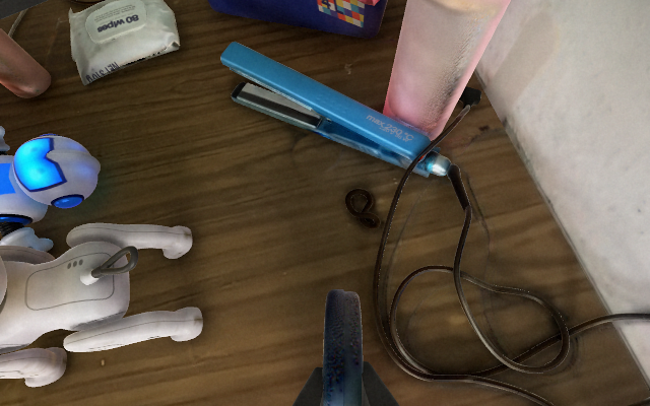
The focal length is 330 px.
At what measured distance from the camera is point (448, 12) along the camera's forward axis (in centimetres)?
22.6

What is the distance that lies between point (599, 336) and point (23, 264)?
1.603 ft

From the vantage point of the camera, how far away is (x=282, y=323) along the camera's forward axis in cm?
30.9

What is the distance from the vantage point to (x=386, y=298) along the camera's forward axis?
31.6cm

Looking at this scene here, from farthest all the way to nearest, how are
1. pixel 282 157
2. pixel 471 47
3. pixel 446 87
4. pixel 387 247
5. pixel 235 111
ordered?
pixel 235 111, pixel 282 157, pixel 387 247, pixel 446 87, pixel 471 47

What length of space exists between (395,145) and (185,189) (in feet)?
0.77

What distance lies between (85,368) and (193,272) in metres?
0.12

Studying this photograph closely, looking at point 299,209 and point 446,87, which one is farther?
point 299,209

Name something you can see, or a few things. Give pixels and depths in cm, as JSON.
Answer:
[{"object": "blue hair straightener", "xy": [307, 95], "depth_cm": 34.0}, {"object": "dark brown hair tie", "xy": [376, 218], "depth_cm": 33.8}, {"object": "white robot dog toy", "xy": [82, 288], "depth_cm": 23.3}, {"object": "hair straightener cord", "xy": [472, 95], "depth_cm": 38.5}, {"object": "white wet wipes pack", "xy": [120, 24], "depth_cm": 41.4}]

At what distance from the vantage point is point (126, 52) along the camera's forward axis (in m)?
0.41

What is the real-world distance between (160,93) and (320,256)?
0.968 feet

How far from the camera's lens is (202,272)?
1.081ft

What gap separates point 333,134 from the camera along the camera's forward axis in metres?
0.37

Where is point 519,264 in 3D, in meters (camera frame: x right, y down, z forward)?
(0.194, 0.061, 0.325)

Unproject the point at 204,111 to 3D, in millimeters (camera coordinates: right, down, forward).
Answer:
(-150, -114, 406)

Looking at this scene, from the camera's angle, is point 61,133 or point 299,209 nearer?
point 299,209

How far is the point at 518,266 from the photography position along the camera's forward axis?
1.065 feet

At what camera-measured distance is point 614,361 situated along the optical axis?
29.1 cm
